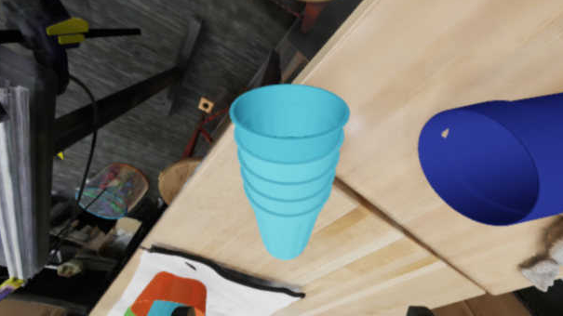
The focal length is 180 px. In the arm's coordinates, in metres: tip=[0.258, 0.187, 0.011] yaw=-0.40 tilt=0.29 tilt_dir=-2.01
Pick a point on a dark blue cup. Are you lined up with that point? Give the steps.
Dark blue cup: at (522, 151)
Spot straight below the gripper: (291, 208)
Offset right in the image ≈ 0.218 m
Offset up in the image ≈ 0.009 m
Image right, in the arm's axes = (cos(yaw), sin(yaw)) = (cos(-0.40), sin(-0.40)) = (0.921, -0.389)
Image up, in the arm's axes = (-sin(yaw), cos(yaw)) = (0.389, 0.921)
Move = offset right · image right + offset up · image up = 0.218 · (0.921, -0.389) + 0.009 · (0.389, 0.921) = (0.204, -0.077) m
Target = tip + move = (0.258, 0.187) + (0.204, -0.077) = (0.462, 0.110) m
Distance to move = √(0.204² + (-0.077)²) = 0.218 m
Lined up (within 0.02 m)? 0.218 ≥ 0.02, so no
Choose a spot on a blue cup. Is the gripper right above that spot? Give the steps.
Blue cup: at (298, 122)
Spot straight below the gripper: (291, 208)
Offset right in the image ≈ 0.008 m
Offset up in the image ≈ 0.036 m
Image right, in the arm's axes = (cos(yaw), sin(yaw)) = (cos(-0.40), sin(-0.40)) = (0.921, -0.389)
Image up, in the arm's axes = (-sin(yaw), cos(yaw)) = (0.389, 0.921)
Move = offset right · image right + offset up · image up = 0.008 · (0.921, -0.389) + 0.036 · (0.389, 0.921) = (0.021, 0.030) m
Target = tip + move = (0.258, 0.187) + (0.021, 0.030) = (0.279, 0.217) m
Distance to move = √(0.021² + 0.030²) = 0.037 m
Lined up (within 0.02 m)? 0.037 ≥ 0.02, so no
